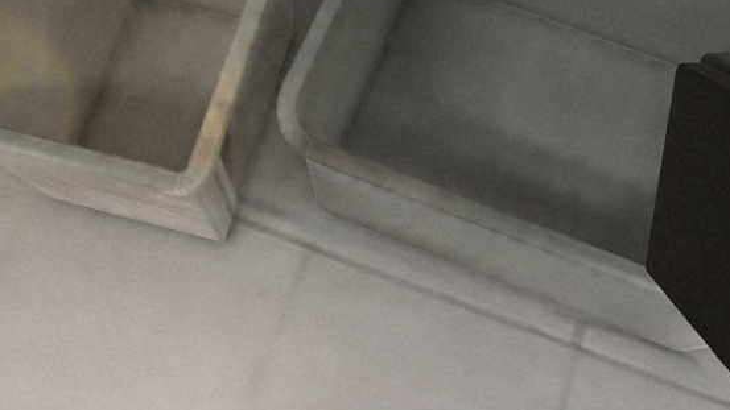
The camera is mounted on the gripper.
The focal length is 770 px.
Would you say the surface at (86, 215) lies more than 1000mm from where the camera is? Yes or no? No
What depth would a depth sensor at the camera report for the surface at (221, 4)? In mm, please. Leave out the unit. 899
Determine whether the surface at (202, 278) is located at a distance greater than 540mm from the camera. Yes or no? Yes
depth from camera for the surface at (48, 311)
In mm, please. Leave out the unit. 815
Compute the depth of the surface at (561, 133) in camera coordinates. In mm, please. Leave out the unit. 890
How much distance separates the camera from the surface at (7, 223)? In mm, please. Leave out the unit. 841
What depth does the camera see the surface at (153, 406) at? In mm, please. Leave out the unit. 790
